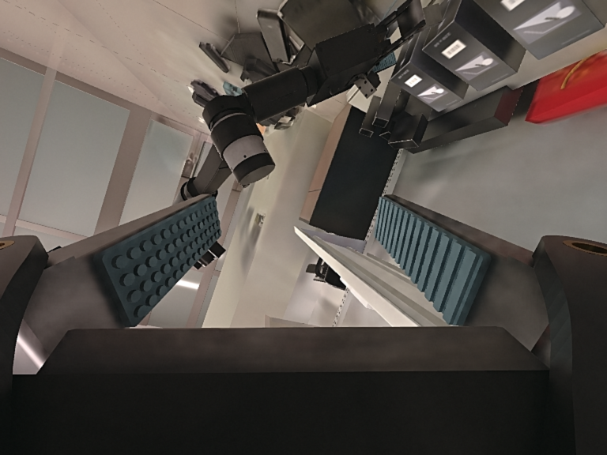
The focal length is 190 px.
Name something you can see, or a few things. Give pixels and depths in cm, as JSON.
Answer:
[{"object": "small black box", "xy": [412, 136], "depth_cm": 62.4}, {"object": "red gift box", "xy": [590, 83], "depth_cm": 40.8}, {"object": "long black box", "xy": [468, 121], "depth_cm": 60.7}]

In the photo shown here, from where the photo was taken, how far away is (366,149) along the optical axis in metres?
1.007

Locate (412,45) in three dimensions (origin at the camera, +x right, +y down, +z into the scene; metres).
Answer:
(0.269, -0.451, 0.473)

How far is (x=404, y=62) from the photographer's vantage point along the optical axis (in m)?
0.483

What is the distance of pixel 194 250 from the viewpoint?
0.079 metres

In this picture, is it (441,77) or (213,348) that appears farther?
(441,77)

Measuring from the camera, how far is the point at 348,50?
0.257m

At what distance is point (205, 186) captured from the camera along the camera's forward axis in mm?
340

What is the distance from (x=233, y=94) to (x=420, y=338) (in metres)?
1.777

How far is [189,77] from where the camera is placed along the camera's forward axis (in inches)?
57.79

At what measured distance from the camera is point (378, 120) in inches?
26.22

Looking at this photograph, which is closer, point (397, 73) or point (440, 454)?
point (440, 454)

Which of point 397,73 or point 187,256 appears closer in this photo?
point 187,256

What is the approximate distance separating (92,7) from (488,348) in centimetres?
204.9

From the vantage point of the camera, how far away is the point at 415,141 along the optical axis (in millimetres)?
632

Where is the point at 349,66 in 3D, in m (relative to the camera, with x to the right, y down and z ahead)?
(0.063, -0.219, 0.261)

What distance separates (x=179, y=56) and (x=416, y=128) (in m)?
1.559

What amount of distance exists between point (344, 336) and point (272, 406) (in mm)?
10
